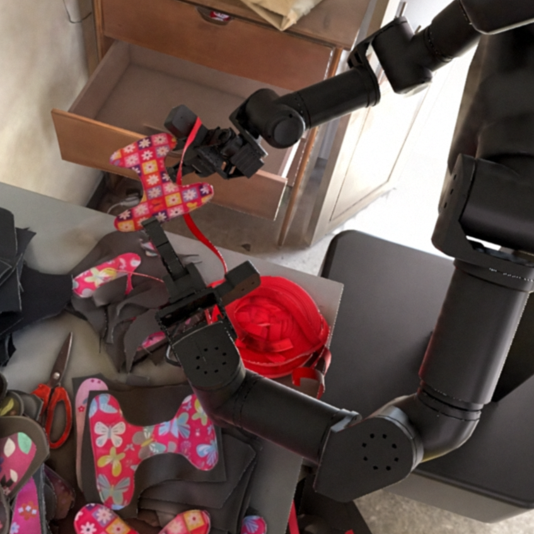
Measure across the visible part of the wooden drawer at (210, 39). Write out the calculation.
True span ~ 53.3 cm
Opposite edges: (101, 6), (326, 74)
Span in pixels = sqrt((326 - 101)**2 + (74 - 6)**2) = 235 px
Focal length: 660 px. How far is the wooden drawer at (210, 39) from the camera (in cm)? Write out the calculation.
Distance = focal length * true span / span in pixels = 660 * 53.3 / 235 = 149.7 cm
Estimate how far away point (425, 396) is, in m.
0.763
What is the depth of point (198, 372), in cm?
87.1
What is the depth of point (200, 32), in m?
1.450
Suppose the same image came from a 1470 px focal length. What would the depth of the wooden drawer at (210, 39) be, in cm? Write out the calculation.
Distance = focal length * true span / span in pixels = 1470 * 53.3 / 235 = 333.4 cm
